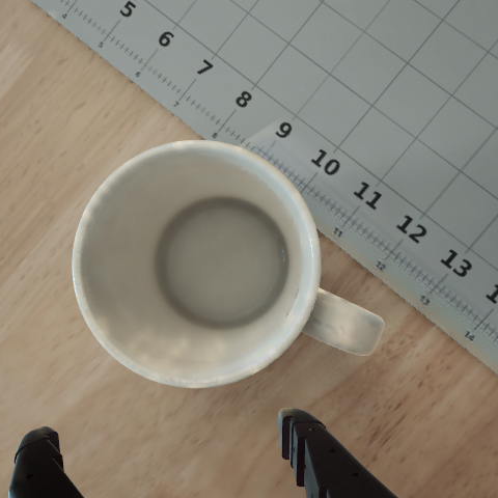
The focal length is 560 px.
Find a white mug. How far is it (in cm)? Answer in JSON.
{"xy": [190, 299], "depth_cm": 27.2}
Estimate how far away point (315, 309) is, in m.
0.184
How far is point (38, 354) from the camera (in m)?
0.289
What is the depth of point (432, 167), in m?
0.261
